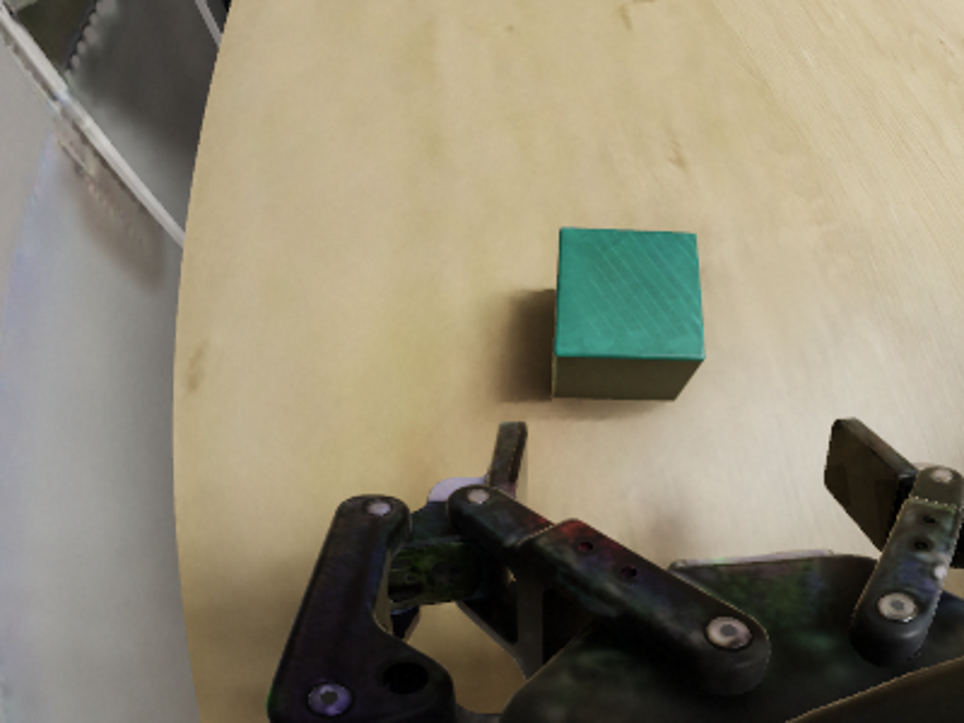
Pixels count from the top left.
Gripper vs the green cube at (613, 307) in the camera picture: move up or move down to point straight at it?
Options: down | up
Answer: up
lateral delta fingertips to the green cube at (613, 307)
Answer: 1.6 cm to the left
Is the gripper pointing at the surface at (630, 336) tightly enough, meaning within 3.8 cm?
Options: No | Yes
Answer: Yes
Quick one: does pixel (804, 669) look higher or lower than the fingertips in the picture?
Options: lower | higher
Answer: lower
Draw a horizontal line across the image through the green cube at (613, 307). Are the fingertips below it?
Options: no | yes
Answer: yes
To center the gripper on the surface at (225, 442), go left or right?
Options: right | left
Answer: left
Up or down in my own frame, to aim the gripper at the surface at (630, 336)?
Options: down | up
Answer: up
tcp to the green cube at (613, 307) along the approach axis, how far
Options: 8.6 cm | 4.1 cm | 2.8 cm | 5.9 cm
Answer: 4.1 cm
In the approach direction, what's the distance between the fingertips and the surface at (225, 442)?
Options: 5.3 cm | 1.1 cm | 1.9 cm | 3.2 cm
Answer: 5.3 cm
